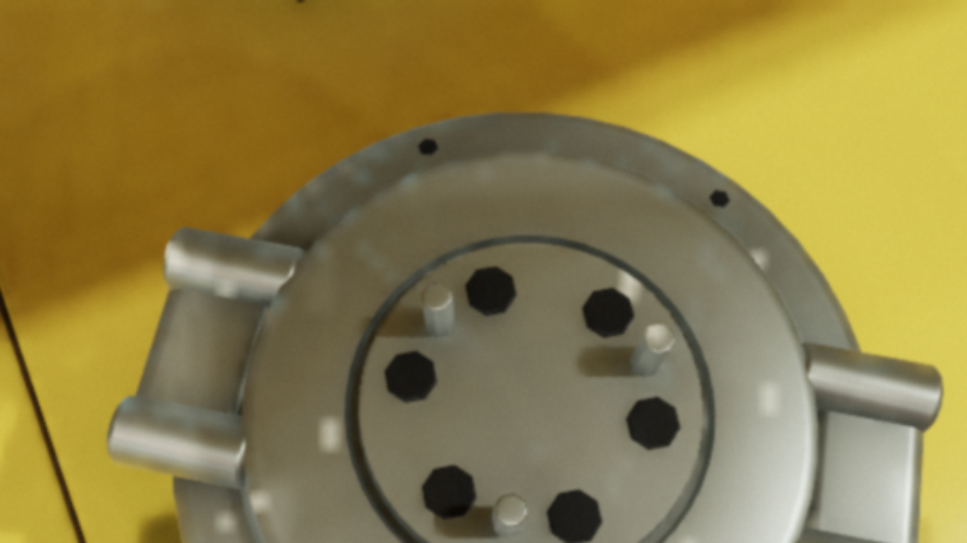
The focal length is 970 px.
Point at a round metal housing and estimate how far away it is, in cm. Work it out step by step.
Position in the image: (453, 422)
Endpoints: (136, 392), (943, 392)
Apparent span = 943 − 136 = 807 px
Real span ≈ 10.2 cm
Depth = focal length × real span ÷ apparent span = 970 × 10.2 ÷ 807 = 12.3 cm
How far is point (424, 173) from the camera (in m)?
0.131
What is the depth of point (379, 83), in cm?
22.3
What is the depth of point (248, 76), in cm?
22.3
